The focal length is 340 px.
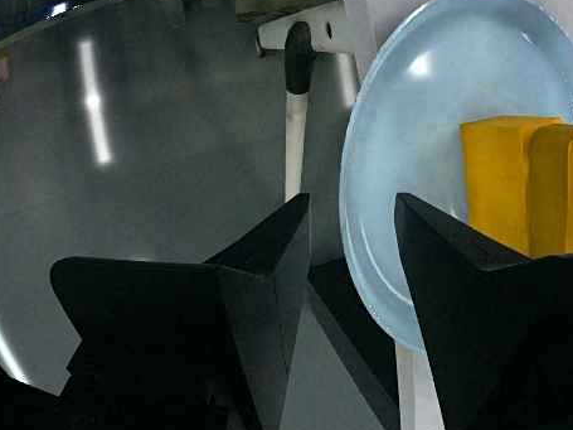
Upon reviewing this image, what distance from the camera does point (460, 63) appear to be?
131mm

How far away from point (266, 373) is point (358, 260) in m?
0.087

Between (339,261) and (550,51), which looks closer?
(550,51)

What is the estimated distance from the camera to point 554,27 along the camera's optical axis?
0.390 ft

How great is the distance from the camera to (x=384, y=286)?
5.89 inches

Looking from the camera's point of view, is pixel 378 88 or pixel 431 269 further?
pixel 378 88

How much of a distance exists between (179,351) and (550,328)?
0.054 metres

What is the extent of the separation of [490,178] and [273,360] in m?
0.117

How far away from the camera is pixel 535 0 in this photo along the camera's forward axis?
138 millimetres

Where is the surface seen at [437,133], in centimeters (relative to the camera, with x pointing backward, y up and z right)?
(-13.7, 3.6, 6.6)

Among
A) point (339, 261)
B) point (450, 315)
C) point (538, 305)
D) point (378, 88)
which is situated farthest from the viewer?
point (339, 261)

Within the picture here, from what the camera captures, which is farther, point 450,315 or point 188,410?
point 450,315

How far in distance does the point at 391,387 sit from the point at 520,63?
18.84 inches

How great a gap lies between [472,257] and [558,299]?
0.024m

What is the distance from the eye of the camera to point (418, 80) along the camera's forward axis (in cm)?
12.9

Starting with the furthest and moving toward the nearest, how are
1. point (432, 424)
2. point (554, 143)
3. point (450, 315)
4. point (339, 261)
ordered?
point (339, 261) → point (432, 424) → point (554, 143) → point (450, 315)

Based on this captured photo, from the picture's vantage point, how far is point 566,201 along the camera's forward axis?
0.298ft

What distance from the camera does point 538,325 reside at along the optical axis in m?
0.039

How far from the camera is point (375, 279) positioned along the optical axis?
147 mm

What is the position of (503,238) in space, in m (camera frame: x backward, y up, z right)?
(-0.129, -0.011, 0.094)

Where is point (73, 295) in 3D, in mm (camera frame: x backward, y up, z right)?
(-44, -12, -32)

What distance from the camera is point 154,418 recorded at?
1.59 inches

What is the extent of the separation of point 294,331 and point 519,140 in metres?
0.104
